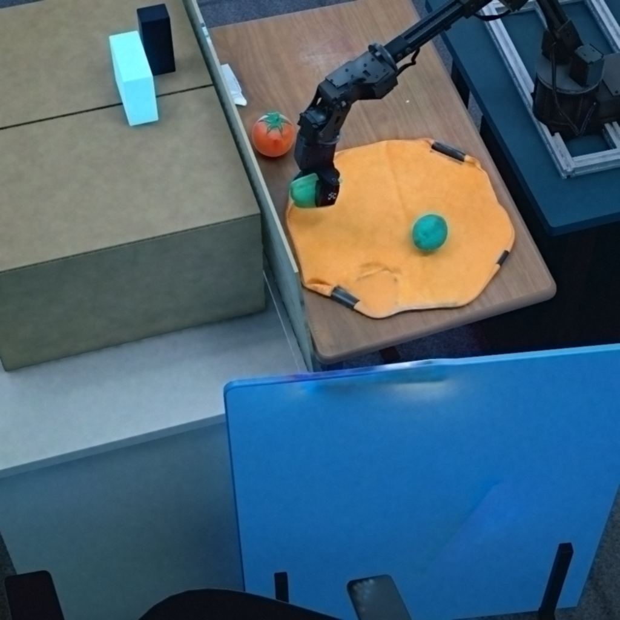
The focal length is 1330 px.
1. The pale blue box located at x=123, y=46 is it farther from camera than the spot at x=587, y=318?
Options: Yes | No
No
2. From the camera, how far is the red tomato located at x=276, y=125?
Options: 5.9 m | 3.3 m | 10.5 m | 1.9 m
1.9 m
3. Tell me how far it is between the pale blue box located at x=123, y=46 and the spot at x=556, y=155.
Options: 0.6 m | 1.2 m | 0.2 m | 0.3 m
0.6 m
4. How far is the spot at x=62, y=323 from me, looking through this camera?
Options: 7.6 m | 0.9 m | 3.7 m | 1.8 m
1.8 m
5. the depth at the spot at x=237, y=230?
Options: 3.4 m | 1.7 m | 1.2 m | 2.4 m
1.7 m
6. how far is it the spot at x=62, y=323 to the red tomato located at x=276, y=125
Options: 1.1 m | 0.7 m | 0.4 m
0.4 m
